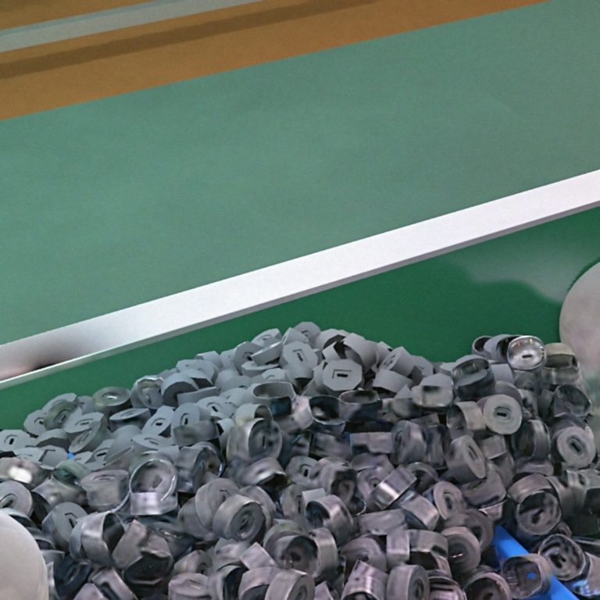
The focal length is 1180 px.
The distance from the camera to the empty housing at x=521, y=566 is 698 mm.
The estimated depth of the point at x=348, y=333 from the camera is 893 mm.
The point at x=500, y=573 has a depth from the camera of 687 mm.
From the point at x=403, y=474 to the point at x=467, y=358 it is 224 mm.
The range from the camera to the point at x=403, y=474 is 696 mm.
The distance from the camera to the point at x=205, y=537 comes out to 676 mm.
